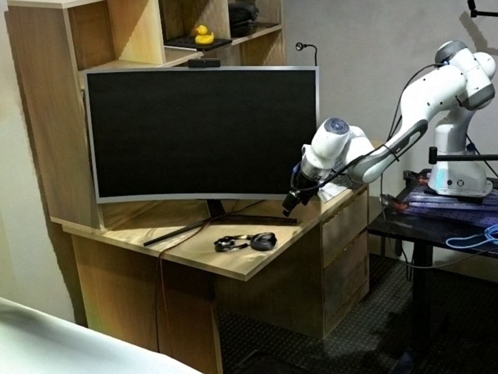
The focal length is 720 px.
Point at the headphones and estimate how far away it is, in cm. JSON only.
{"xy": [267, 242], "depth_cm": 224.1}
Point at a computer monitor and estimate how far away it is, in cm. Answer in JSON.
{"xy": [221, 145], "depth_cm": 228.7}
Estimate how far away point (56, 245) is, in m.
2.62
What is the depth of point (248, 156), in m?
2.29
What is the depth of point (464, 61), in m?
2.06
